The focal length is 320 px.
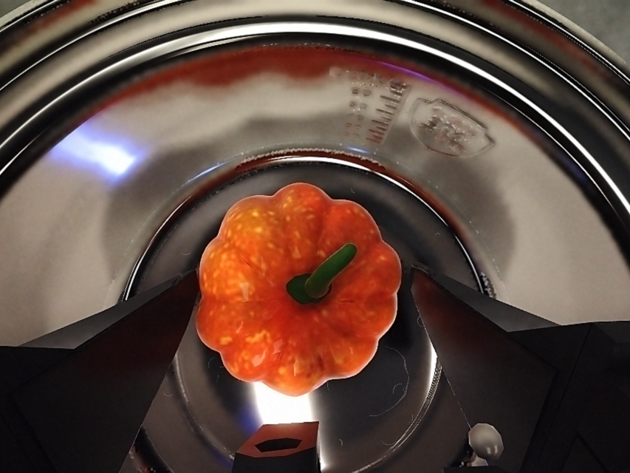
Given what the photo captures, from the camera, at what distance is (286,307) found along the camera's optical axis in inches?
4.30

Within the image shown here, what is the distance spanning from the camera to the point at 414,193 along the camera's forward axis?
160 millimetres

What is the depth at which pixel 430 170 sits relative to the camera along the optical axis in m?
0.141

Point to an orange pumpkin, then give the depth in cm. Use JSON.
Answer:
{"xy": [295, 302], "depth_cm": 10.9}

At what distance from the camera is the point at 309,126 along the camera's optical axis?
0.453ft

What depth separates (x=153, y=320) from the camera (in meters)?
0.100

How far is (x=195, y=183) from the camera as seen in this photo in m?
0.159

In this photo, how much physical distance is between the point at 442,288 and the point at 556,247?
1.75 inches

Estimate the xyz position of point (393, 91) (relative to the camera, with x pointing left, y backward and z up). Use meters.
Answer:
(-0.026, -0.101, 0.047)

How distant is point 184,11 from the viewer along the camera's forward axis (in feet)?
0.280

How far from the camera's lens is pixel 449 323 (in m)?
0.096

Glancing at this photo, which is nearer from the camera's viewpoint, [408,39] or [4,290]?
[408,39]

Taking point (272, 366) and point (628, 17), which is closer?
point (272, 366)

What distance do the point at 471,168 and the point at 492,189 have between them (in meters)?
0.011

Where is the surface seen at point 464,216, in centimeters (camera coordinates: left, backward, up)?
(-7.3, -15.0, 1.0)

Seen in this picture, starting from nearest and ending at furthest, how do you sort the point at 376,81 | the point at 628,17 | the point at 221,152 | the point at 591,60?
the point at 591,60 < the point at 376,81 < the point at 221,152 < the point at 628,17

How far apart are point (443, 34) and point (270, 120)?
7.1 cm

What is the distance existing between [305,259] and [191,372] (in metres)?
0.095
